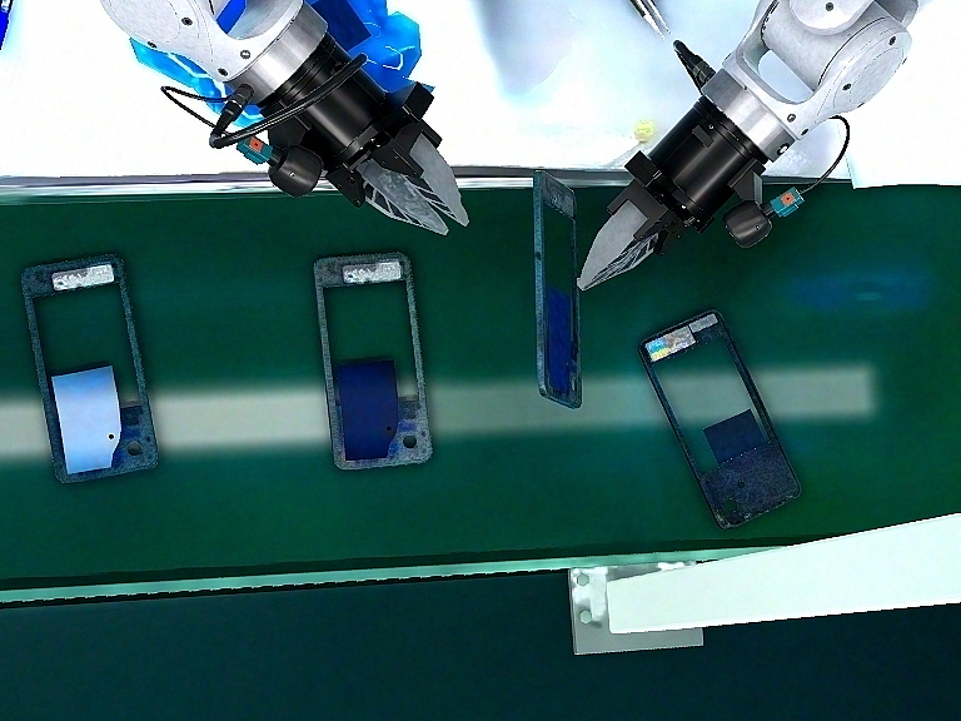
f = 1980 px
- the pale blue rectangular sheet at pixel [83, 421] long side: 0.07 metres
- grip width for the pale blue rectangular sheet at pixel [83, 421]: 0.04 metres
